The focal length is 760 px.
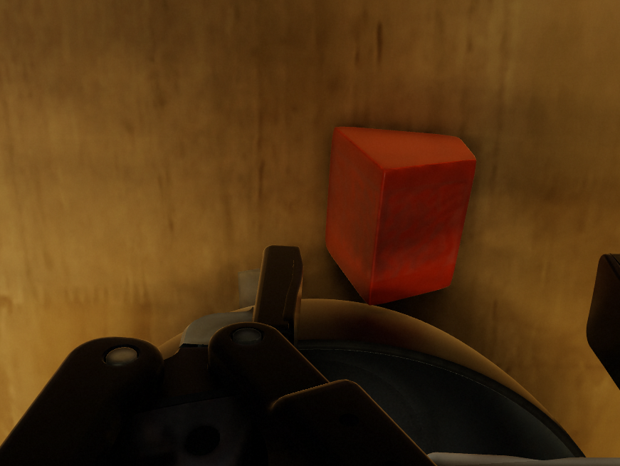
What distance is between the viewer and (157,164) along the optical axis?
0.752ft

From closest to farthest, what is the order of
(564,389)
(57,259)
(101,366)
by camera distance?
(101,366)
(57,259)
(564,389)

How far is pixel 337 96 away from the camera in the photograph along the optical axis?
0.222m

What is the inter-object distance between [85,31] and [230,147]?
5.2 cm

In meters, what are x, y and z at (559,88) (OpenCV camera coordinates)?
(0.073, -0.042, 0.222)

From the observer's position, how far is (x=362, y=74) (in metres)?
0.219

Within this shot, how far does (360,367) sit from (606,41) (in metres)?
0.127

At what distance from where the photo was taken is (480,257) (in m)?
0.243

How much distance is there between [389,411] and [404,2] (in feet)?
0.444

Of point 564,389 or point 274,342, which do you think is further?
point 564,389

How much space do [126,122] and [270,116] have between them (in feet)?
0.140

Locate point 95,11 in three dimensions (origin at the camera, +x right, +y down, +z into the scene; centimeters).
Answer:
(-6.0, -6.2, 21.1)

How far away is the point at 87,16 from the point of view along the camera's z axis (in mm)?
212

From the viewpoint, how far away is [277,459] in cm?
9.7

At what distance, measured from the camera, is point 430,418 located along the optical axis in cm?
26.3

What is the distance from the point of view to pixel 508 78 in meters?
0.221

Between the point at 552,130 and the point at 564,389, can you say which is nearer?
the point at 552,130
